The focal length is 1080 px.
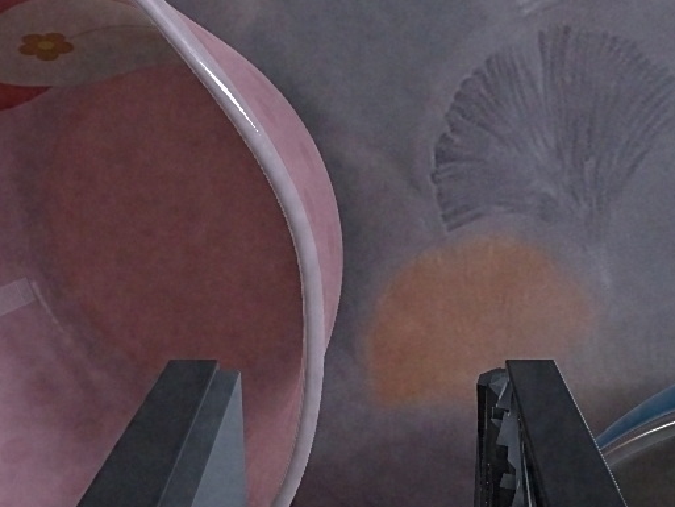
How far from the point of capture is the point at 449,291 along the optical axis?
247 millimetres

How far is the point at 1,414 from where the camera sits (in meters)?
0.270

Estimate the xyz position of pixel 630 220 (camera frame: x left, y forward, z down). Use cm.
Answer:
(-6.1, 22.3, -0.7)

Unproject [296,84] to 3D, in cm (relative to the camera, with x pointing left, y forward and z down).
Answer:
(0.9, 25.1, -3.8)

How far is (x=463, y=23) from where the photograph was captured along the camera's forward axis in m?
0.229

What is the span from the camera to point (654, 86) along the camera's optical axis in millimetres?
215

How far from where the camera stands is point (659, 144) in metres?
0.217

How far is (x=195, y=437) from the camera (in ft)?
0.393

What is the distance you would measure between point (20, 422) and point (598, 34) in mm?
165

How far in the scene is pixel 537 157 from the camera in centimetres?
22.9

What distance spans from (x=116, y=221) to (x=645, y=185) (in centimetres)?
13.1

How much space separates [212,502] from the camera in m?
0.117

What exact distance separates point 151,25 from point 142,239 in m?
0.055
